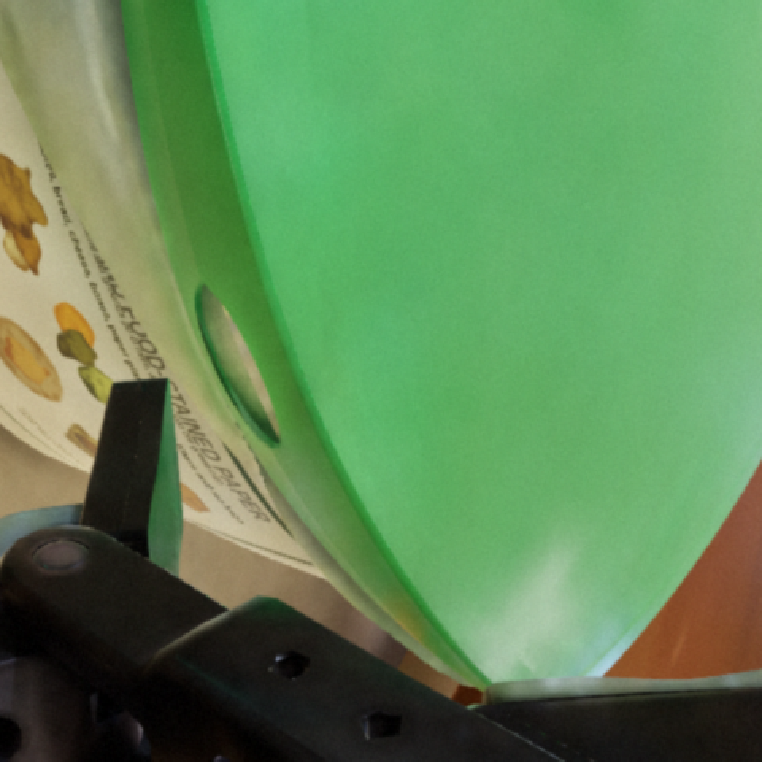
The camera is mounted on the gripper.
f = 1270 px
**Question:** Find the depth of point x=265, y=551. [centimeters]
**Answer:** 37.2 cm

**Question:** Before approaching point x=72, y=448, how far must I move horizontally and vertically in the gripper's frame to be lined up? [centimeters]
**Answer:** 8.5 cm left and 11.2 cm down

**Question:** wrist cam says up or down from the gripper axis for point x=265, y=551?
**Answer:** Down

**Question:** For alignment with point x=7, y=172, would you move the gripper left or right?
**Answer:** Left

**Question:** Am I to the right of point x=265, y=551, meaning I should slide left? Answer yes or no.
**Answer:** Yes

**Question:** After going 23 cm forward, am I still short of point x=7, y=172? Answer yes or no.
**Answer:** No

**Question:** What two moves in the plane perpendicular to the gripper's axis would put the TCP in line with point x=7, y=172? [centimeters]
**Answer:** 9.0 cm left and 1.1 cm down

